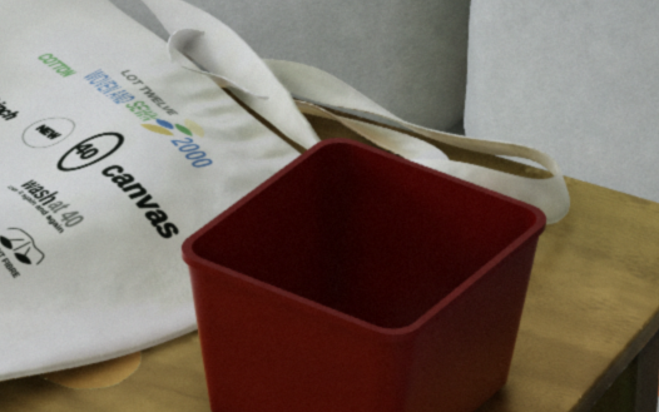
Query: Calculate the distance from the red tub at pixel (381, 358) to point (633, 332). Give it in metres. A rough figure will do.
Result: Roughly 0.2 m.
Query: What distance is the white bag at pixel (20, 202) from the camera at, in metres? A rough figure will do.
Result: Roughly 2.1 m.
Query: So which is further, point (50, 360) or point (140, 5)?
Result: Point (140, 5).
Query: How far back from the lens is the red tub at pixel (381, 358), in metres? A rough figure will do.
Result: Roughly 1.9 m.
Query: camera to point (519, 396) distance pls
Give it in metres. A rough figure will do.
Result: Roughly 2.0 m.
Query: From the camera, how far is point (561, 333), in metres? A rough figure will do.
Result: Roughly 2.1 m.
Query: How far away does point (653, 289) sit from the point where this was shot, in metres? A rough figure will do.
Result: Roughly 2.1 m.
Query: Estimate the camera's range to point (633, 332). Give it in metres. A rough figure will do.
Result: Roughly 2.1 m.
